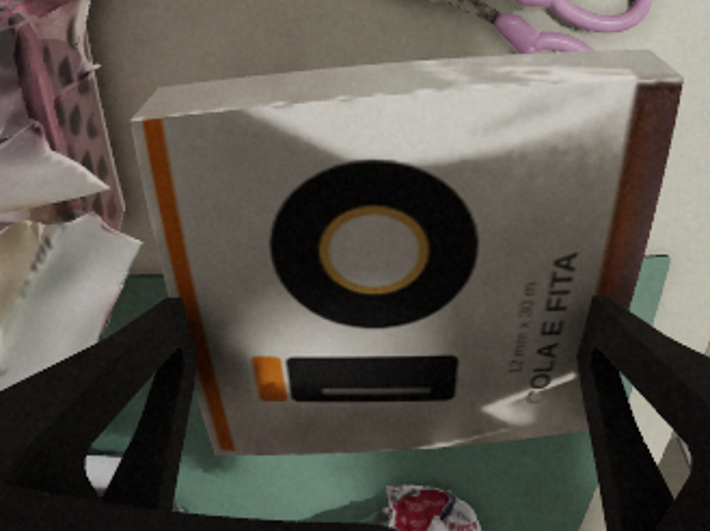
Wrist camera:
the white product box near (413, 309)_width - 105 mm
